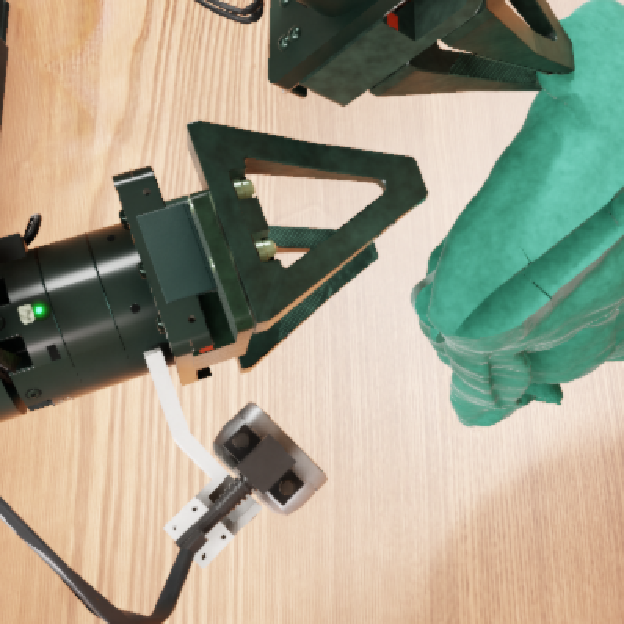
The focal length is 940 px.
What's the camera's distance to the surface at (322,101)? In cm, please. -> 75.4
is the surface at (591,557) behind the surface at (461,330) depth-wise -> yep
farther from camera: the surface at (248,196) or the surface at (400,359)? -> surface at (400,359)
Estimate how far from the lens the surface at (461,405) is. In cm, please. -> 51.4
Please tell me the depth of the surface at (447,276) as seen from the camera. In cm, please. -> 36.5
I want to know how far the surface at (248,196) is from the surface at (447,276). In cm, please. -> 9.6
